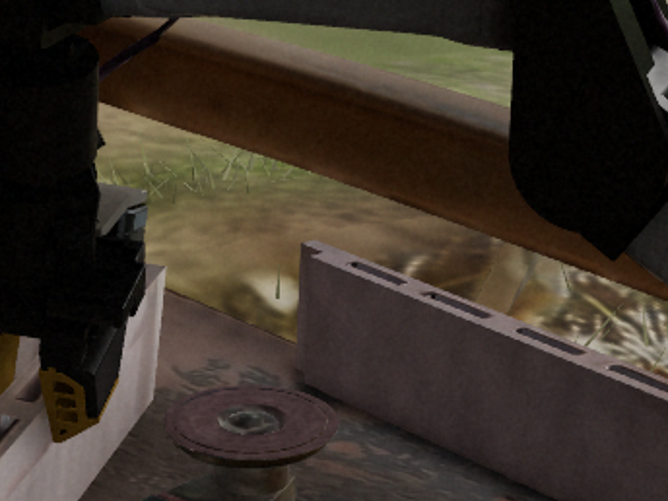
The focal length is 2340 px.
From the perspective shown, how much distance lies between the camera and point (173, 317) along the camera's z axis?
58.87 inches

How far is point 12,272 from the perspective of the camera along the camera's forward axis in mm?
1035

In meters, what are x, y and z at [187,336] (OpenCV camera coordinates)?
(-0.092, 0.054, 1.463)

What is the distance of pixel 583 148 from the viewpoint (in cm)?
90.8

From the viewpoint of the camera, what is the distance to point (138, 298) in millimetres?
1061

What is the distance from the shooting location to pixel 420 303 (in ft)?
4.293

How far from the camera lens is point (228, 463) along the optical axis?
1063mm

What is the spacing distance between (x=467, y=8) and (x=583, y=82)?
0.058 m

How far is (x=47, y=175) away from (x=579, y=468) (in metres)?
0.371

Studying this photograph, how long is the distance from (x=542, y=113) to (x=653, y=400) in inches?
12.61

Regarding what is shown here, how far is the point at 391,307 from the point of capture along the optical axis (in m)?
1.328

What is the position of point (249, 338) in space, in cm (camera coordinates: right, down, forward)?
(-5.3, 5.5, 146.5)

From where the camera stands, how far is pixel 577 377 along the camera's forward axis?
48.32 inches

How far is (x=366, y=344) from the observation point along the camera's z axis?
4.429 feet

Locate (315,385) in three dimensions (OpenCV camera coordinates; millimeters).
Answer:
(-11, 80, 1391)

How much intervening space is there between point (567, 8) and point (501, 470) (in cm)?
44.4
